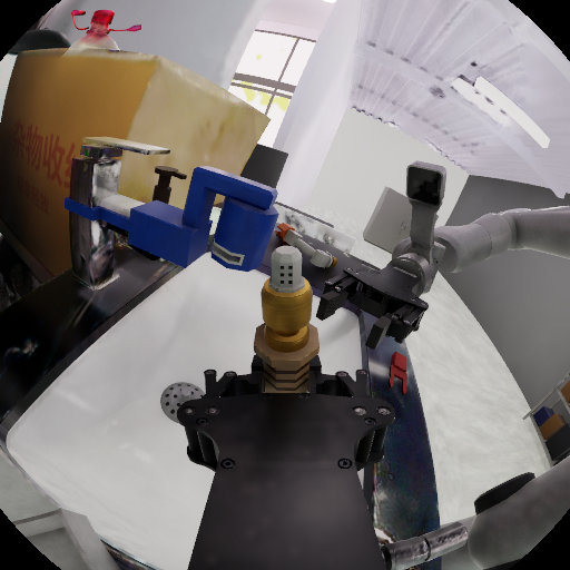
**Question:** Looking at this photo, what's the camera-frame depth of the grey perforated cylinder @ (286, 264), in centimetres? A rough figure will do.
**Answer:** 10 cm

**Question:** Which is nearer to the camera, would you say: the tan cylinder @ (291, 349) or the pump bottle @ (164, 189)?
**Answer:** The tan cylinder

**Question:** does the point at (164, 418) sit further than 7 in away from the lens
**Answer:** Yep

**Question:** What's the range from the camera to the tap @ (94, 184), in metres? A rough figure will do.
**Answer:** 0.18 m

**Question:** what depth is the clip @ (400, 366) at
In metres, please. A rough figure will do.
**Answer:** 0.31 m

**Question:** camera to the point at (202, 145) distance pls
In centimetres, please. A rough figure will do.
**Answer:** 42 cm

